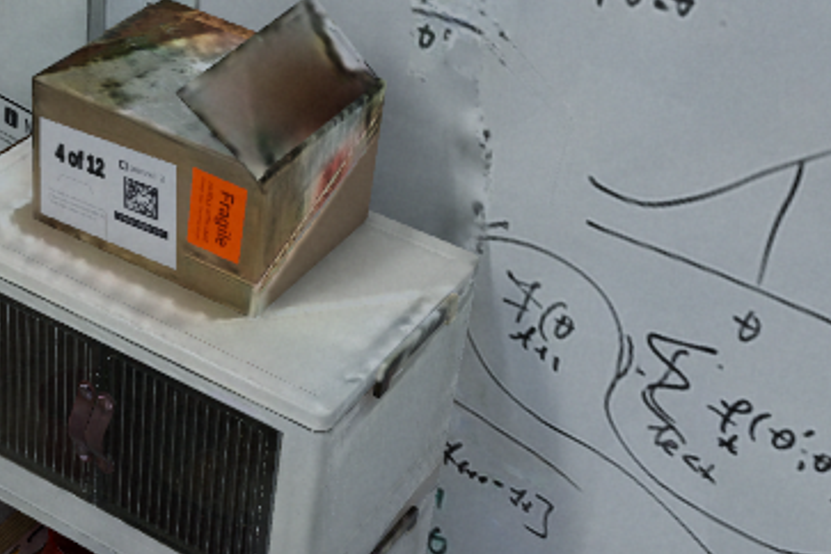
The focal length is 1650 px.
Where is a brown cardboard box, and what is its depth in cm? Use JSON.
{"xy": [259, 172], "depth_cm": 138.7}
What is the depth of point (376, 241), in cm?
159.2
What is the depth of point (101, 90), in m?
1.482
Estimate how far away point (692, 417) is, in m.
1.582
